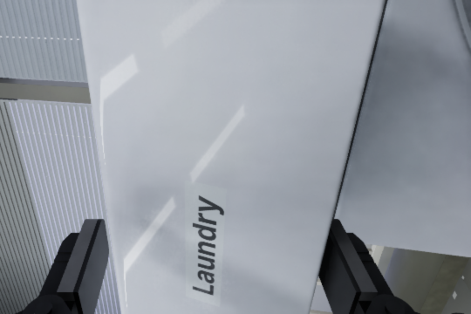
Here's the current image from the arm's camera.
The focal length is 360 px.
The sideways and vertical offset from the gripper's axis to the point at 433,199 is 16.4 cm right and 5.4 cm down.
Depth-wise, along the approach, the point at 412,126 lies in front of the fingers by 9.6 cm.
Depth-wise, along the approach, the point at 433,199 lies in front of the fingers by 8.9 cm.
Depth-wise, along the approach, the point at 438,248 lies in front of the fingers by 8.5 cm.
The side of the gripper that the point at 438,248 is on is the right.
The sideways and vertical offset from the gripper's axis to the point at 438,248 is 18.0 cm right and 9.7 cm down.
